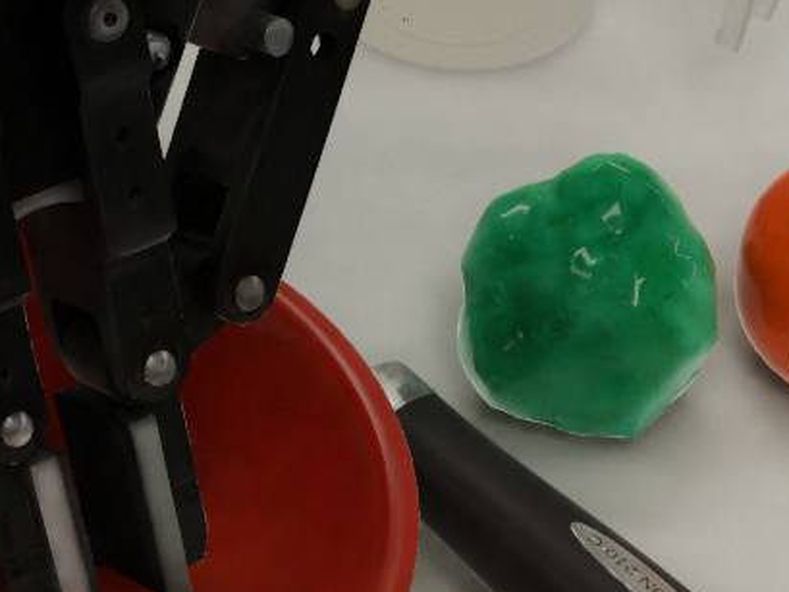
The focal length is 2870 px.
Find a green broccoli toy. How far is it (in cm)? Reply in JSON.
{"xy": [577, 309], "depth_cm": 57.4}
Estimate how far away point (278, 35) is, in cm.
43.2
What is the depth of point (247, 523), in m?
0.54
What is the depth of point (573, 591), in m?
0.54
